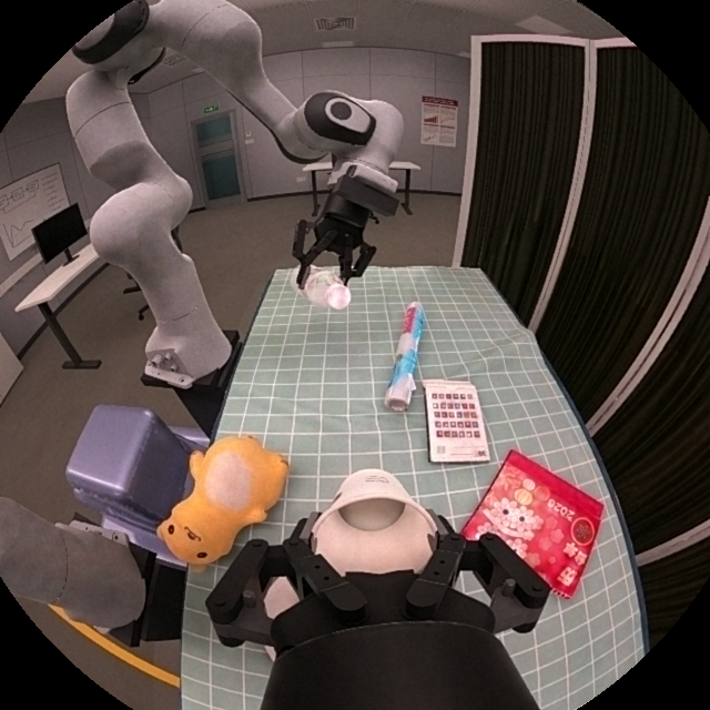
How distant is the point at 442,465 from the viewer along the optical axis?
0.413m

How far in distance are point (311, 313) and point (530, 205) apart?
0.935 m

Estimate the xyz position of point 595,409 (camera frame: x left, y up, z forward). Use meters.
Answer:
(-0.806, -0.184, 0.720)

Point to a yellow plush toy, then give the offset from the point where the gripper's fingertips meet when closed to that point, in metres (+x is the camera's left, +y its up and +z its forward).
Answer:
(242,475), offset (0.144, -0.030, 0.134)

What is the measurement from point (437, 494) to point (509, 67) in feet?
4.522

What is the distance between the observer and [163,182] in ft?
1.109

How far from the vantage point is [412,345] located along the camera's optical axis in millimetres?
562

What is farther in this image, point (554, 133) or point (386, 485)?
point (554, 133)

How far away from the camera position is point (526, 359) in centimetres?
57.0

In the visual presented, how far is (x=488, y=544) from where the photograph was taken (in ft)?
0.373

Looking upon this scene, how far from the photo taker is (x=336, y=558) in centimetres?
15.6

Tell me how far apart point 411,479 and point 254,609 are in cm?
35.4

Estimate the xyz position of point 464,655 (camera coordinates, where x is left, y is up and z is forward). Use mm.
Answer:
(-25, -69, 36)

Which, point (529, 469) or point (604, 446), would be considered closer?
point (529, 469)

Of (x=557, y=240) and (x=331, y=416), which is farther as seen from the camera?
(x=557, y=240)

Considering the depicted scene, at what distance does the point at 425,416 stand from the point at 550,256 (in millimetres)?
904

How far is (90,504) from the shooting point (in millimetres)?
365

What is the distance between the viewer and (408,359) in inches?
20.95
